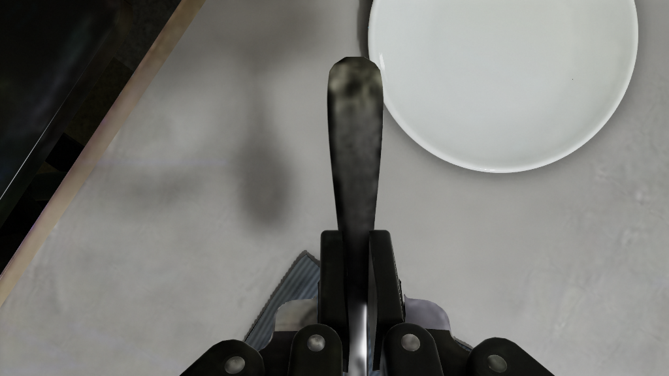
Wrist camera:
Of the spot at x=361, y=142 and the spot at x=266, y=66, the camera is closer to the spot at x=361, y=142.
From the viewpoint, the spot at x=14, y=198 is farther than the spot at x=441, y=325 by approximately 17.7 cm.
Going straight from the spot at x=14, y=198 to the spot at x=361, y=142 covers 26.2 cm.
The spot at x=592, y=49 sits 24.8 cm from the camera.
